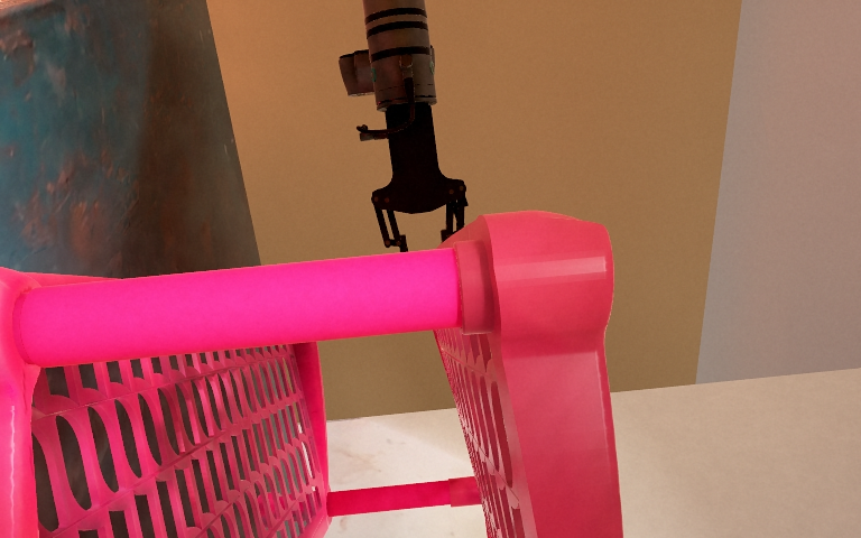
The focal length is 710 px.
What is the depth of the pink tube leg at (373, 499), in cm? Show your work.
True size ≈ 13.2 cm
Edges: (326, 504), (449, 492)
Size in pixels = sqrt((449 - 326)^2 + (504 - 492)^2) = 124 px
Depth = focal length * true size / size in pixels = 710 * 13.2 / 124 = 75.6 cm
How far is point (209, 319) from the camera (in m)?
0.214
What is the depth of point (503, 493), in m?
0.305
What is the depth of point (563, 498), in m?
0.206
